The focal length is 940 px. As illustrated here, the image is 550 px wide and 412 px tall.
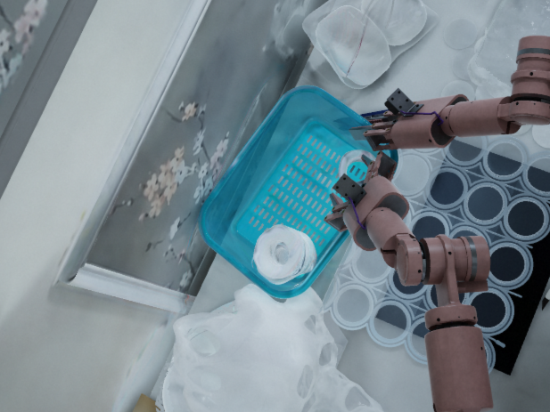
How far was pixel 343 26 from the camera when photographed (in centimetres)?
143.7

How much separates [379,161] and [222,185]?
261 mm

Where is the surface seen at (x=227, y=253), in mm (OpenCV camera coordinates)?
(-72, 72, 1442)

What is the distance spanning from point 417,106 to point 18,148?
0.579 metres

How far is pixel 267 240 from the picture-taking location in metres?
1.396

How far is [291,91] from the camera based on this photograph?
4.787 ft

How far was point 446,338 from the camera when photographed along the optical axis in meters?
1.066

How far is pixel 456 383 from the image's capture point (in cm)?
104.8

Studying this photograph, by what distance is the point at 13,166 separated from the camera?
3.265ft

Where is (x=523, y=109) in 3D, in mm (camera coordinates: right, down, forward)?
(301, -118, 1140)

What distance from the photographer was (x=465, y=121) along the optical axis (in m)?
1.224

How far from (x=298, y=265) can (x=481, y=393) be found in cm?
40.5

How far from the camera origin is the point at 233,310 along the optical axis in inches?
58.12

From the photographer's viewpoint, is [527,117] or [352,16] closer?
[527,117]

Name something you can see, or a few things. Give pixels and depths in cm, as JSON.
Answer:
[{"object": "blue plastic basket", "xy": [236, 239], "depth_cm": 150.2}, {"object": "translucent ring sheet", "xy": [521, 223], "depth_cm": 139.7}]

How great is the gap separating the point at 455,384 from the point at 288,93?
58.4 cm

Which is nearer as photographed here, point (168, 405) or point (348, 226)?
point (348, 226)

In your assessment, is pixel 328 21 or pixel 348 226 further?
pixel 328 21
